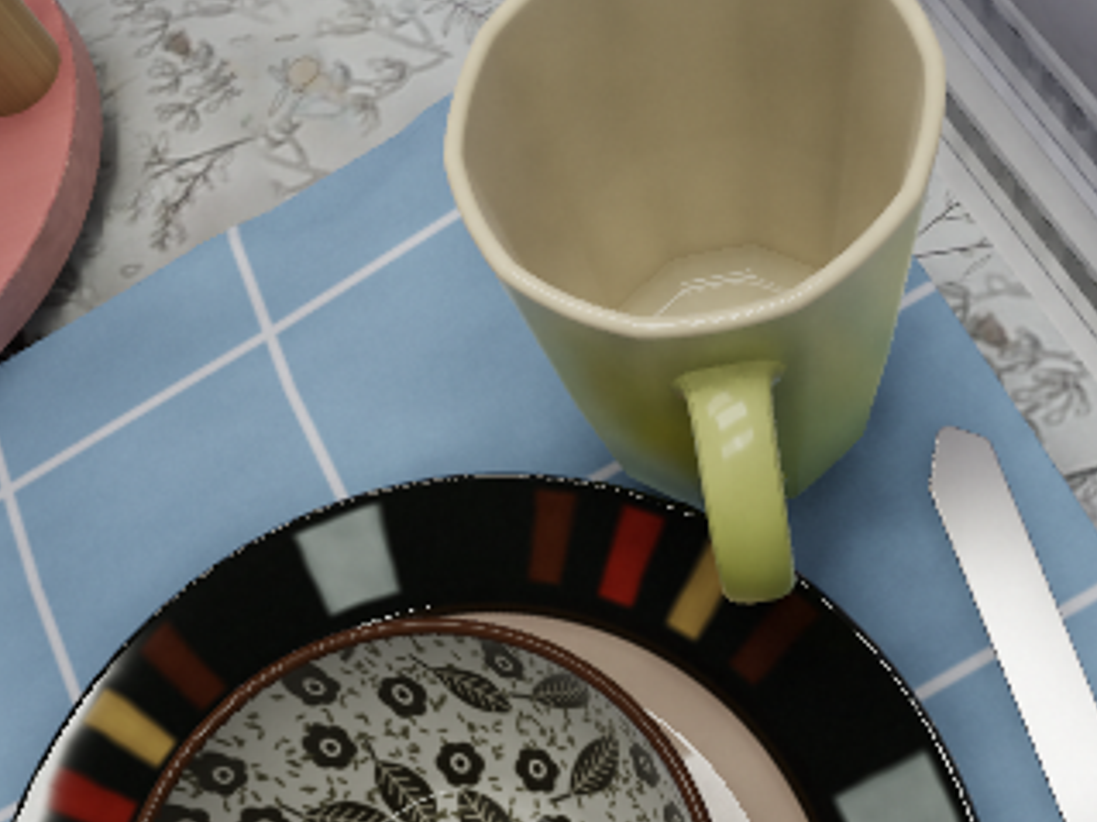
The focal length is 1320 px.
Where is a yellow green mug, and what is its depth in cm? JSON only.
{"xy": [730, 300], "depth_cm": 32.1}
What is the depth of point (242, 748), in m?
0.268
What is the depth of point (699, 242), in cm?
31.5
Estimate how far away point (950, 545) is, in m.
0.301
